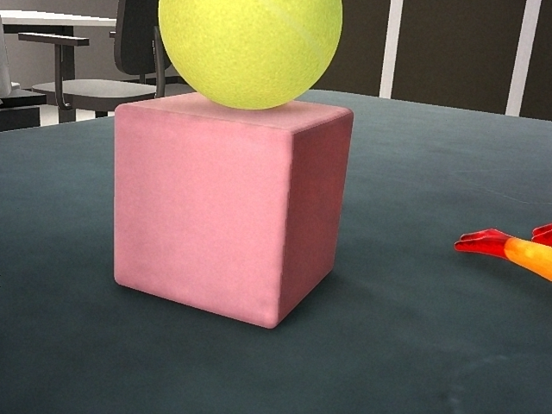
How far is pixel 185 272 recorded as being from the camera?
0.22 m

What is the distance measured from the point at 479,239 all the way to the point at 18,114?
0.47 meters

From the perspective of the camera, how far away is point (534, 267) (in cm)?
25.2

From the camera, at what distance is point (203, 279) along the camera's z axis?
0.713 feet

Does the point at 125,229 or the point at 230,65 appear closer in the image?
the point at 230,65

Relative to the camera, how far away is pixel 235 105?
0.22 m

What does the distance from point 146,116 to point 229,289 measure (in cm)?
6.7

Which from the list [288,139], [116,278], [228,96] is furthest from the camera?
[116,278]

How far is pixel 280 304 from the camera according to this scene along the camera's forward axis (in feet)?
0.69

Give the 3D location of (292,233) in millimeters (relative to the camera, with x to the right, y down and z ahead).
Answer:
(6, 9, 209)

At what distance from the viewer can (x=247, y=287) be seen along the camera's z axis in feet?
0.69

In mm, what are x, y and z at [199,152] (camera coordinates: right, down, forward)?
(-26, -19, 206)

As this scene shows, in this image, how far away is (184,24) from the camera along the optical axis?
0.661 feet

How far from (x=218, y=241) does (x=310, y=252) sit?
38mm

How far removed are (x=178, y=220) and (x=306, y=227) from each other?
4.6 cm

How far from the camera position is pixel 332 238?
25.3 cm

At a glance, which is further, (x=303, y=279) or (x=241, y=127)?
(x=303, y=279)
